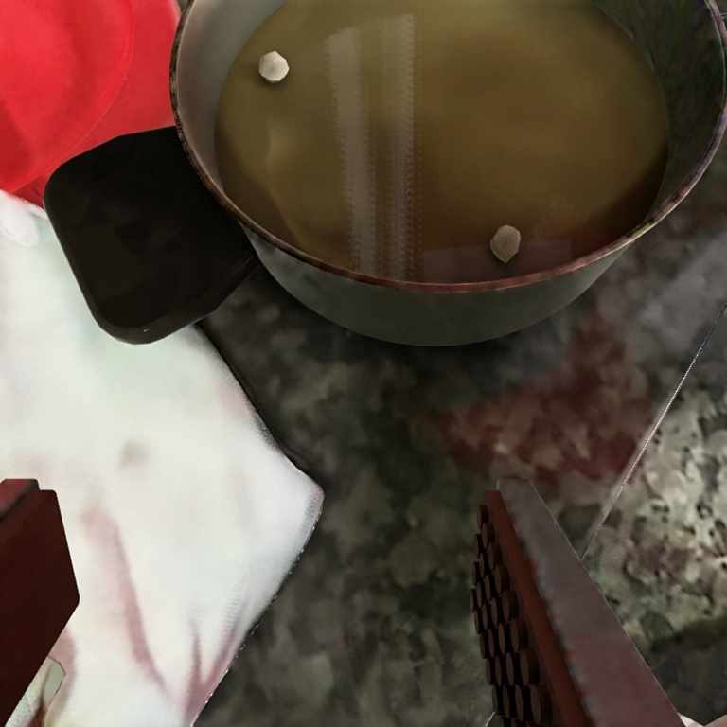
- Where along the depth axis is pixel (588, 183), counting from the camera (inches)? Leave out the unit.
= 9.1
- What is the distance between the camera and pixel (494, 689) (inches)? Leave out the unit.
= 2.7
- I want to know how far pixel (16, 323) is from the camera. Report lengths in inches. Leave out the unit.
= 8.6
